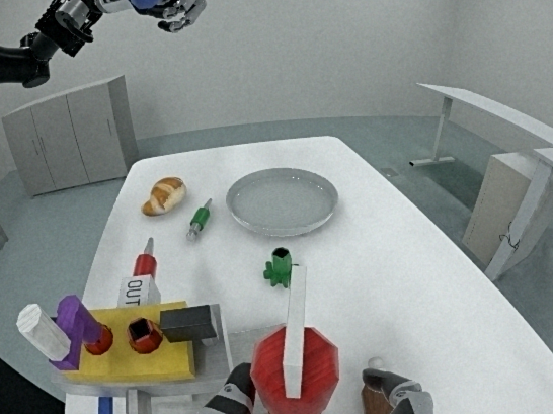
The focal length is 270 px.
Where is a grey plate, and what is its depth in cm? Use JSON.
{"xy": [289, 197], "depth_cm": 47.6}
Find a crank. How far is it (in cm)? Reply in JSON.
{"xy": [71, 315], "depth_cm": 11.0}
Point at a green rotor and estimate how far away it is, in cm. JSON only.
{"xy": [279, 266], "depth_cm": 31.7}
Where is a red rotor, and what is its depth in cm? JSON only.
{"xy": [152, 337], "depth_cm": 14.3}
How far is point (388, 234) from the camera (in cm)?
41.8
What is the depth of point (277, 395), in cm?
8.3
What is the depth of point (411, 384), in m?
0.087
